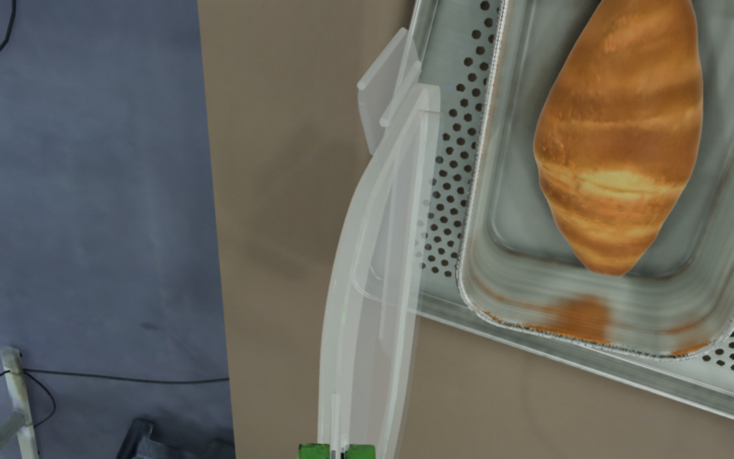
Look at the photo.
Q: What's the camera depth reading for the brown bread at (628, 178)? Round it.
A: 1 foot
Q: Pick the farther one: the container lid at (386, 290) or the point at (182, 223).
A: the point at (182, 223)
Q: Where along the depth axis is the point at (67, 316), counting from the camera? Round it.
A: 6 feet
